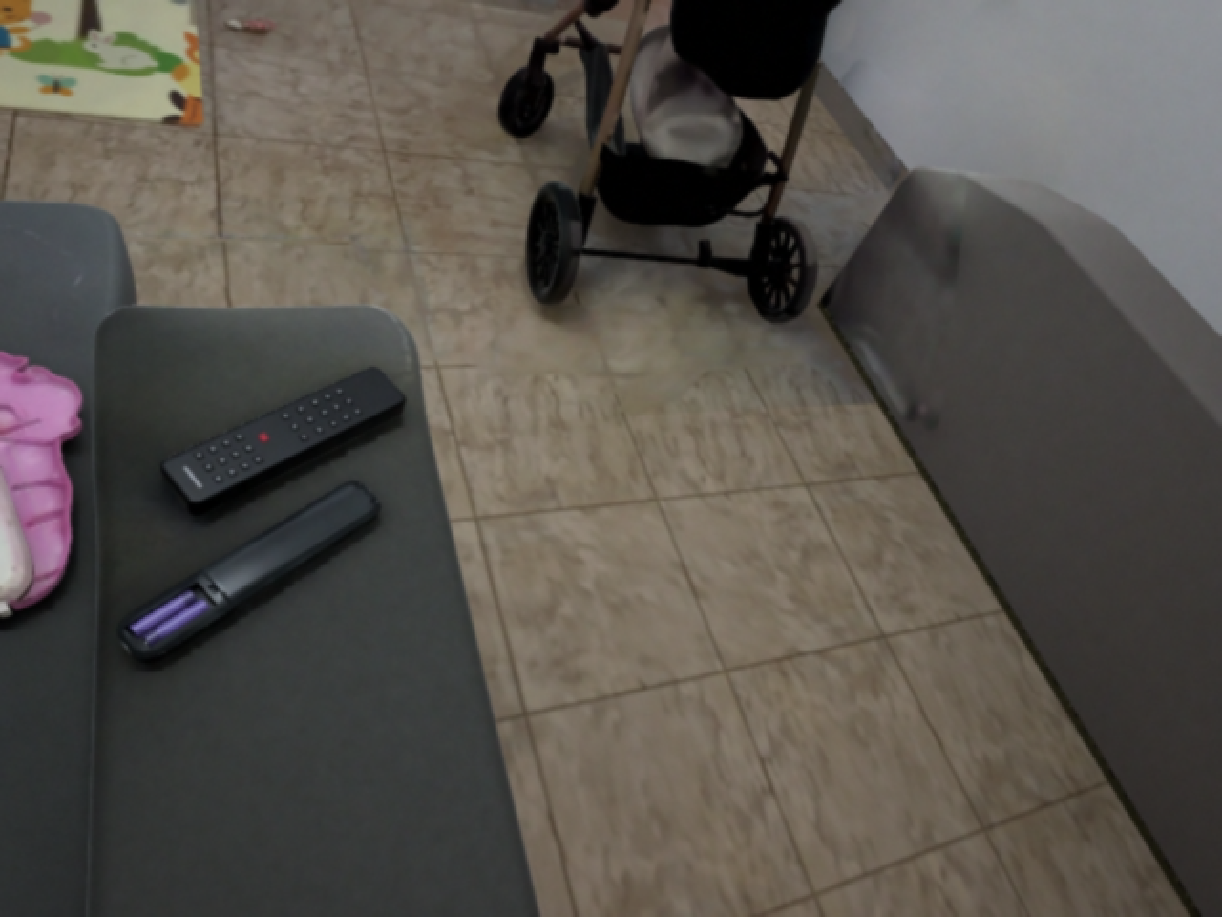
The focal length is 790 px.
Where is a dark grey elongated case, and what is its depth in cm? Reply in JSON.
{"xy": [314, 526], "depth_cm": 61.9}
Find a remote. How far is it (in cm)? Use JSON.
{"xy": [344, 415], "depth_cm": 67.8}
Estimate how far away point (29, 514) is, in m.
0.711
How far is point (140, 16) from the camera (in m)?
1.907
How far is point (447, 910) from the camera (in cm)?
51.3
